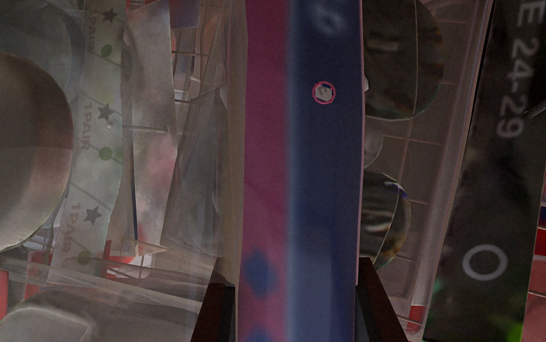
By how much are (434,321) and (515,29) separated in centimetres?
17.3

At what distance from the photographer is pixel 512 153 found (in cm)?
24.1

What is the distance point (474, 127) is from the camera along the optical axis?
250 millimetres

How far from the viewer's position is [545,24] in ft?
0.80

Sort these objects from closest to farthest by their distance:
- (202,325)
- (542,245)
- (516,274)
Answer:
(202,325) < (516,274) < (542,245)

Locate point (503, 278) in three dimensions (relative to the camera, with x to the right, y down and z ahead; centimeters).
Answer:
(12.5, 5.8, 23.4)

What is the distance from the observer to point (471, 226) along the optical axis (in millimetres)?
243

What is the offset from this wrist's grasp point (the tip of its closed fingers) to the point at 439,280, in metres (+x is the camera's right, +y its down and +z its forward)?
(0.087, 0.023, 0.096)

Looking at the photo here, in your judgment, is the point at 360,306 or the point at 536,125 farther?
the point at 536,125

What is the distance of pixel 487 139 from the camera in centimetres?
24.7

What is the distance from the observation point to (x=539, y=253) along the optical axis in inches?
16.67

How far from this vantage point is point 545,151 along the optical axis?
23.5 cm

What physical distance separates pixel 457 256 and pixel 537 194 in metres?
0.05

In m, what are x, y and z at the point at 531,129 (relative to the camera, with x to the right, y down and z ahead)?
(0.144, -0.023, 0.239)

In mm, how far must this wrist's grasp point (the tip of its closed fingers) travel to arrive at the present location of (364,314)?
33

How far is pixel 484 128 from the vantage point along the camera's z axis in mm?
248

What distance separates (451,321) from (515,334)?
31mm

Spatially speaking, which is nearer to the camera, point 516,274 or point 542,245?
point 516,274

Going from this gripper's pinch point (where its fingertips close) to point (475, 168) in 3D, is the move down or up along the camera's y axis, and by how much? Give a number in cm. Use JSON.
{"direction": "up", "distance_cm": 4.0}

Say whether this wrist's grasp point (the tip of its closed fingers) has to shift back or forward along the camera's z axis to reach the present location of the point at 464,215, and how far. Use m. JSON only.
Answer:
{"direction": "forward", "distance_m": 0.097}

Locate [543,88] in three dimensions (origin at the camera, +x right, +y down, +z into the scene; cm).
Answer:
(15.0, -4.6, 24.0)

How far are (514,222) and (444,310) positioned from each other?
0.202ft

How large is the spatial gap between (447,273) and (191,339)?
178 millimetres

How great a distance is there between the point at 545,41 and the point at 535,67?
0.050 feet

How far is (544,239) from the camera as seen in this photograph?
0.42 metres

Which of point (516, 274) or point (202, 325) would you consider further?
point (516, 274)

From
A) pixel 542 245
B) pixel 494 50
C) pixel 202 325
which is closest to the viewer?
pixel 202 325
